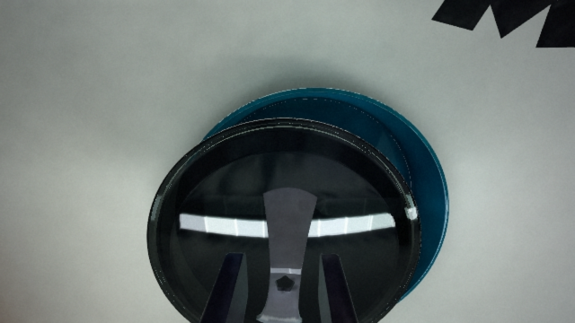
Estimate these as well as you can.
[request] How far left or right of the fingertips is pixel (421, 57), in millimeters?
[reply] About 62 mm to the right, I think.
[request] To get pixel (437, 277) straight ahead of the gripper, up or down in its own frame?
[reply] In the tool frame, the vertical direction toward pixel (437, 277) is down.
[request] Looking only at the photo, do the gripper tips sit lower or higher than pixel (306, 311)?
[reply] The gripper tips are higher in the photo.
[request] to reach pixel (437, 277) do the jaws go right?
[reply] yes
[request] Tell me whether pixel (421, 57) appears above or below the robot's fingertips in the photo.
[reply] In the photo, pixel (421, 57) is above the robot's fingertips.
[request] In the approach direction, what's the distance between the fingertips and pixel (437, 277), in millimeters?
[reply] I'd say 40 mm.
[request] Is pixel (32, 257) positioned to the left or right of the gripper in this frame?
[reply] Going by the photo, left.
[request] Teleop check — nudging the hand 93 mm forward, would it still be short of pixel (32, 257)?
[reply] no
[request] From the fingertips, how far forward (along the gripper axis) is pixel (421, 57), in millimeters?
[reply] Roughly 44 mm.
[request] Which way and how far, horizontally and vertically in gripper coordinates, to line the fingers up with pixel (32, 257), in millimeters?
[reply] Move the gripper 140 mm to the left and 27 mm down.
